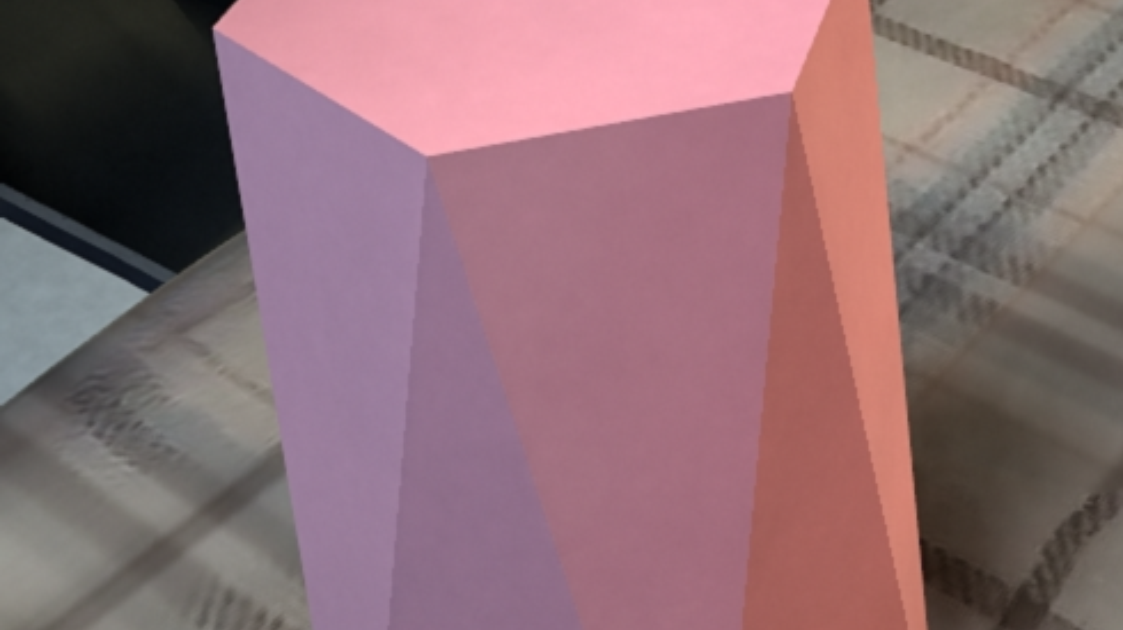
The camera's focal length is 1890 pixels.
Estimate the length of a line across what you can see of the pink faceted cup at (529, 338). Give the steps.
True span ≈ 5.6 cm
Edges: (268, 363), (896, 305)
Span in the image = √((896 - 268)² + (363 - 305)²) = 631 px
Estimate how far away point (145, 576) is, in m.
0.237
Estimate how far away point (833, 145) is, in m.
0.155
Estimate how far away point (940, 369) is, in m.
0.264
